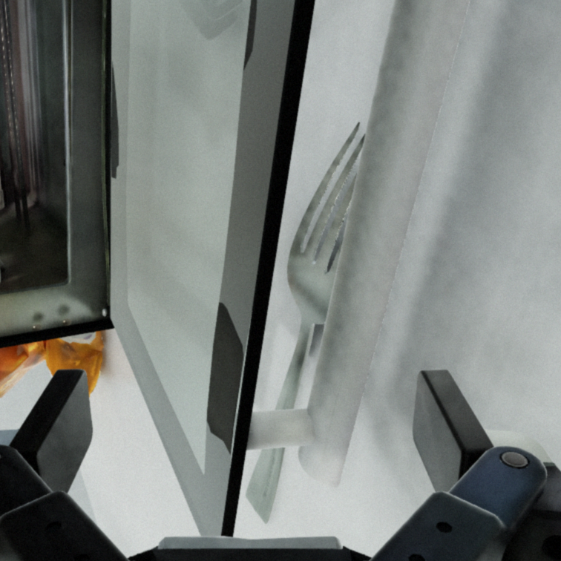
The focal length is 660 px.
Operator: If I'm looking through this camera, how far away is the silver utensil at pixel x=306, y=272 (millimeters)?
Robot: 241 mm
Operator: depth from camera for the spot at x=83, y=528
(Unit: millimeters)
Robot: 101 mm
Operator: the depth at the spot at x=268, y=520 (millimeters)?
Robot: 326 mm
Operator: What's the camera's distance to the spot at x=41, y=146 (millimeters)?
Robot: 404 mm
